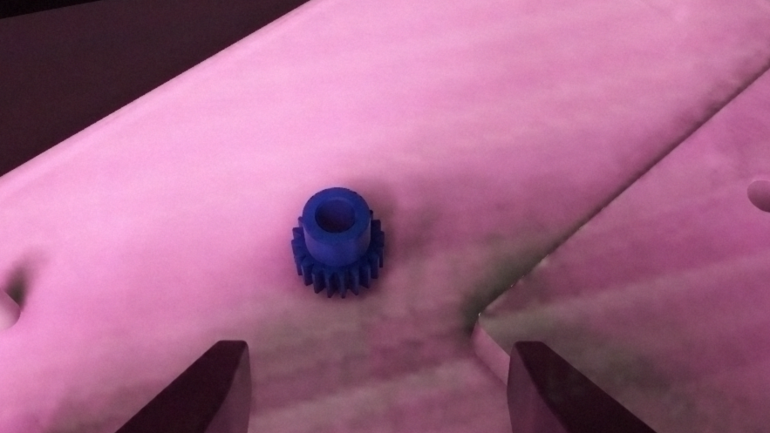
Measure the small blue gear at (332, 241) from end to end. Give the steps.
Physical size: about 2.1 cm
Edge pixels: (291, 240), (383, 244)
Size in pixels = sqrt((383 - 291)^2 + (244 - 240)^2) = 92 px
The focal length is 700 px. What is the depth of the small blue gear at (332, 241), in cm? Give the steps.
Distance from the camera = focal length * physical size / size in pixels = 700 * 2.1 / 92 = 16.0 cm
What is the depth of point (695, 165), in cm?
16.9
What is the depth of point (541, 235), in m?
0.174
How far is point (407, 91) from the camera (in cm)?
20.0
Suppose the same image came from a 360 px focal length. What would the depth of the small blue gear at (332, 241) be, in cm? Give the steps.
Distance from the camera = focal length * physical size / size in pixels = 360 * 2.1 / 92 = 8.2 cm
